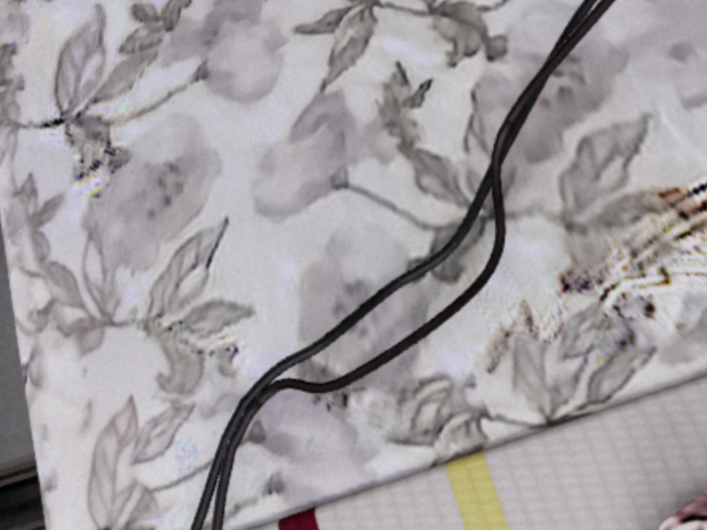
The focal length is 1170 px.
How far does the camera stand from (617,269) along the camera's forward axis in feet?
1.627

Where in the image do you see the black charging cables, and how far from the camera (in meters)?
(374, 298), 0.488 meters

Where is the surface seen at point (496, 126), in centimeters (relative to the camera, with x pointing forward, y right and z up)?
(54.0, 6.7, 6.5)

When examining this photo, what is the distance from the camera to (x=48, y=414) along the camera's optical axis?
56.1cm

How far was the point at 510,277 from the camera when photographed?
20.11 inches

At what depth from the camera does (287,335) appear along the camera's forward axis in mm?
537

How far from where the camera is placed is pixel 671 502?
0.454 meters

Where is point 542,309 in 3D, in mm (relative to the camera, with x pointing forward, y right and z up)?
(502, 82, -19)

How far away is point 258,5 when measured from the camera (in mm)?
606

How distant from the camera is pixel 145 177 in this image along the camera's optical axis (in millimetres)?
593

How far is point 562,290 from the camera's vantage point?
50.1 cm
